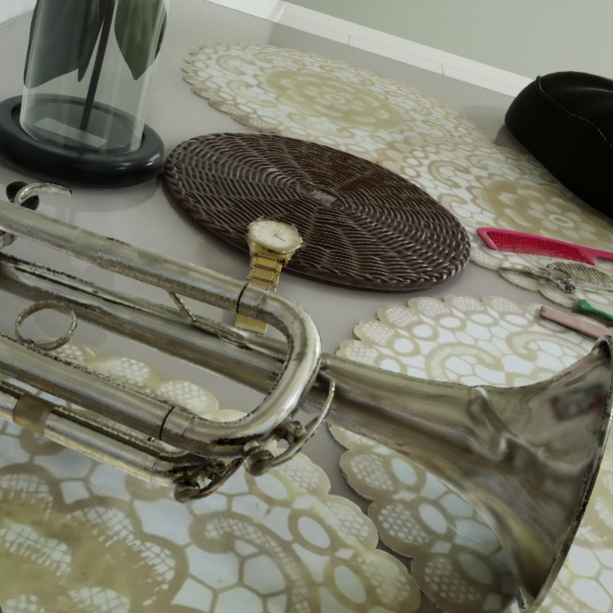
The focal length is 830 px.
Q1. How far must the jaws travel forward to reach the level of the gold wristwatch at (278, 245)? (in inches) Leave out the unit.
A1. 16.7

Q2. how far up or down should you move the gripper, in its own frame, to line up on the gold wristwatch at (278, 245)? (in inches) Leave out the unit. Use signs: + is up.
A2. -2.9

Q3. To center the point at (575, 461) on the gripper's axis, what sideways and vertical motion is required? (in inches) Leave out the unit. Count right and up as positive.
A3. 4.5, -3.2

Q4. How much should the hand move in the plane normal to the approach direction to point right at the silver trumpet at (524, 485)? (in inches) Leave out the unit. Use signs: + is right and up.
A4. 4.0, -3.9

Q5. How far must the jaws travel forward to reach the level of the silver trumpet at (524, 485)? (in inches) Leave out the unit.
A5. 7.5

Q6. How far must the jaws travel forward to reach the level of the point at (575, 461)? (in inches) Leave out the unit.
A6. 7.0

